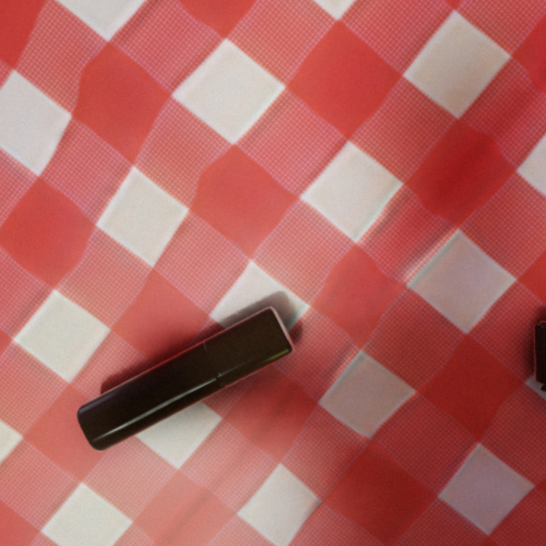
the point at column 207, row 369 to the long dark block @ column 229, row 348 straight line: 1.0cm.
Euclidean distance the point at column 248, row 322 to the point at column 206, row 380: 2.3cm.
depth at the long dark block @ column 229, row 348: 15.3cm.
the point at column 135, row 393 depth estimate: 15.5cm.
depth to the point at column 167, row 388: 15.4cm.
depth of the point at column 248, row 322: 15.5cm.
